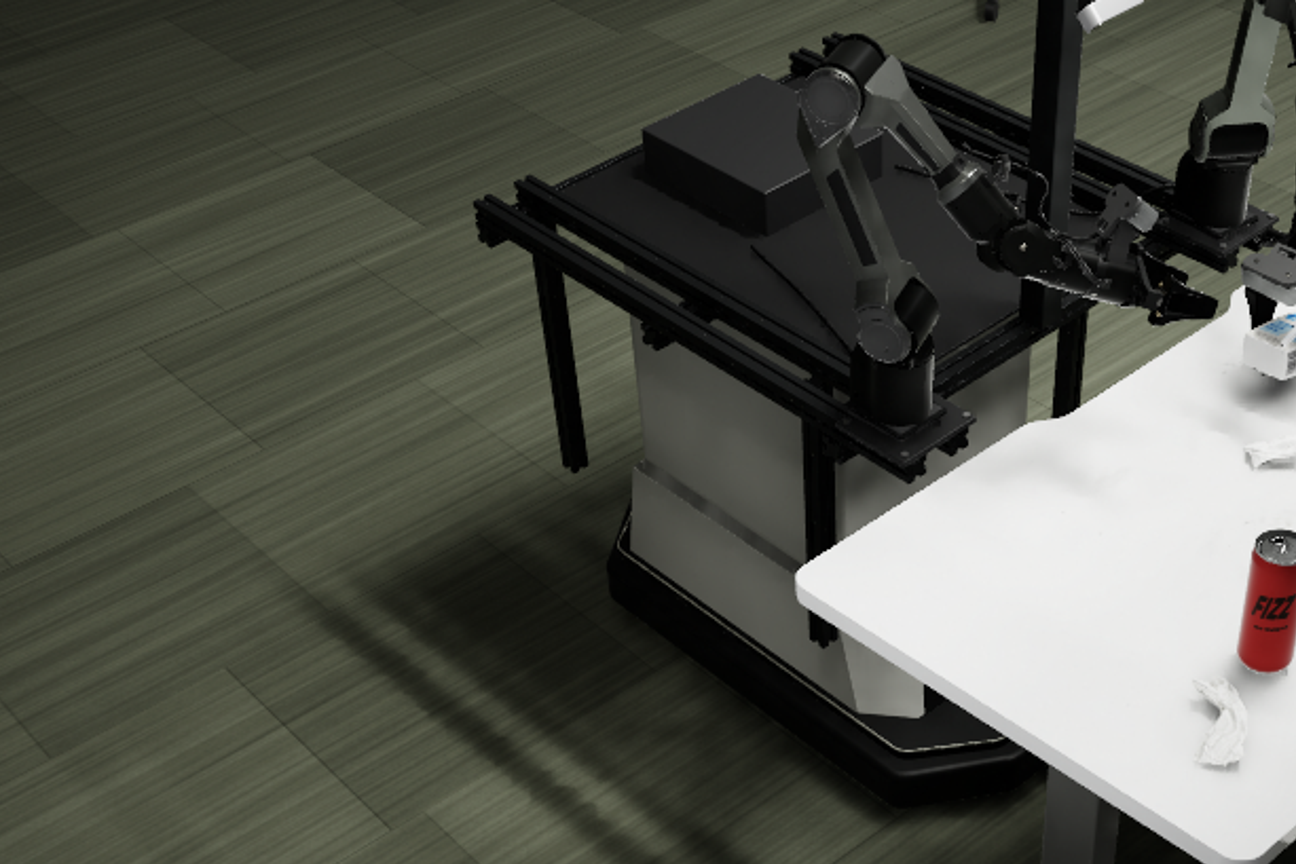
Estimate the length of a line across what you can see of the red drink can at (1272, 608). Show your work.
Physical size ≈ 14.8 cm
Endpoints: (1262, 673), (1285, 530)
Apparent size = √((1285 - 1262)² + (673 - 530)²) = 145 px
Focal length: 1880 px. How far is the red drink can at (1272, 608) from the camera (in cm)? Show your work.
Distance = focal length · physical size / apparent size = 1880 · 14.8 / 145 = 191.9 cm
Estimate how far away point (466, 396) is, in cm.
364.3
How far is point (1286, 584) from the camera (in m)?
1.791
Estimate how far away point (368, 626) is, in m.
3.127
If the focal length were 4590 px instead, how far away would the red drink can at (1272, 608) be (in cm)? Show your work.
Distance = focal length · physical size / apparent size = 4590 · 14.8 / 145 = 468.5 cm
